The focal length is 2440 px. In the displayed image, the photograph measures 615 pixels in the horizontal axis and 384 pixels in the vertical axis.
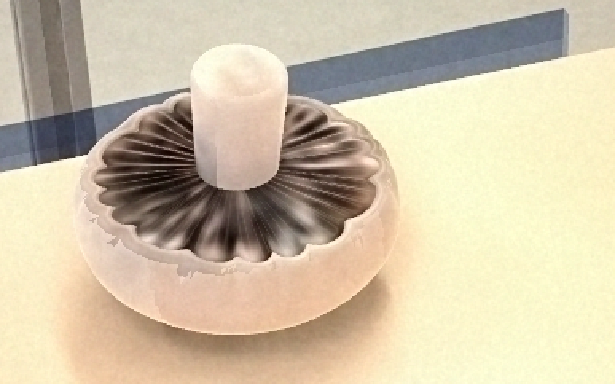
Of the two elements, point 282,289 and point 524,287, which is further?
point 524,287

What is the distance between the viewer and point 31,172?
395 millimetres

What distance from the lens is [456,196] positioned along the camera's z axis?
385mm

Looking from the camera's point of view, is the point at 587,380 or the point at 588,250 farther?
the point at 588,250

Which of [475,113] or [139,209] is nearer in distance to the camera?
[139,209]

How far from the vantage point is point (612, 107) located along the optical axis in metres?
0.402

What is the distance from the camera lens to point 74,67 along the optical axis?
78.0cm

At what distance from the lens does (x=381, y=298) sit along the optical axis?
0.366 m

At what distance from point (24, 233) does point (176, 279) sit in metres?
0.048

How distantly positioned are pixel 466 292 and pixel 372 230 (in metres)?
0.024

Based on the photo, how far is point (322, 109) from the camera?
371 mm

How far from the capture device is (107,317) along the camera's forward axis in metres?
0.365

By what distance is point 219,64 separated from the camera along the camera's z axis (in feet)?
1.133

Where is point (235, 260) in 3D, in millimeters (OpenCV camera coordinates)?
(-10, 10, 342)

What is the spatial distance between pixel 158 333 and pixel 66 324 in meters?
0.014

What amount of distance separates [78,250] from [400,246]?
0.164 ft

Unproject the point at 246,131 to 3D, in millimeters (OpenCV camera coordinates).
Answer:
(-9, -9, 345)

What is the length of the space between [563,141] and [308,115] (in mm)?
49

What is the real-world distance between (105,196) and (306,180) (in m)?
0.029

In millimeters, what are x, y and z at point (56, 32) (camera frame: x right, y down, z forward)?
(-80, -51, 778)

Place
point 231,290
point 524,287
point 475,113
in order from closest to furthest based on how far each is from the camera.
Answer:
point 231,290
point 524,287
point 475,113

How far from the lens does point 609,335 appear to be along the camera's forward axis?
0.357 meters

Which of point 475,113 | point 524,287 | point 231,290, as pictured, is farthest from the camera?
point 475,113
